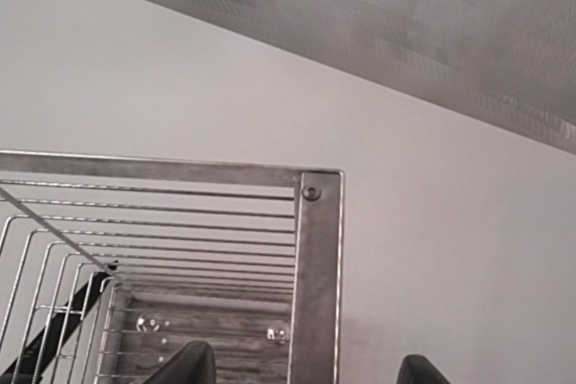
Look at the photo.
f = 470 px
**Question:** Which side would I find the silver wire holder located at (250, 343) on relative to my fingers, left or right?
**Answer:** left

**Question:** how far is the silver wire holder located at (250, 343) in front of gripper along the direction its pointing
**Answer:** about 20.7 cm

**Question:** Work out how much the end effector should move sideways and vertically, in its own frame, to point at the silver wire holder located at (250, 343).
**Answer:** left by 4.6 cm and down by 11.5 cm

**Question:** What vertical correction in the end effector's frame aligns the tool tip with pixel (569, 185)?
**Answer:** down by 2.0 cm

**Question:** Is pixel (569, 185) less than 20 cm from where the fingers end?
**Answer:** no

